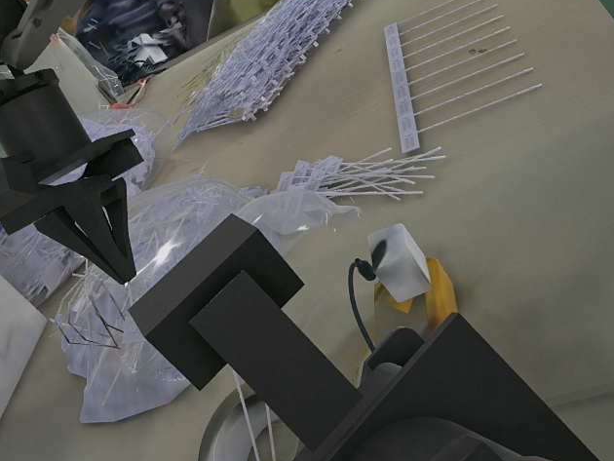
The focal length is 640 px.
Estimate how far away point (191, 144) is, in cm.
107.5
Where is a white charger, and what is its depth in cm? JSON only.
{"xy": [398, 267], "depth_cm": 47.9}
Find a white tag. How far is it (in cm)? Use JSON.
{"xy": [408, 140], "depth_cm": 72.5}
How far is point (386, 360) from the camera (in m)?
0.223
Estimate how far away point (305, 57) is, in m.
1.094
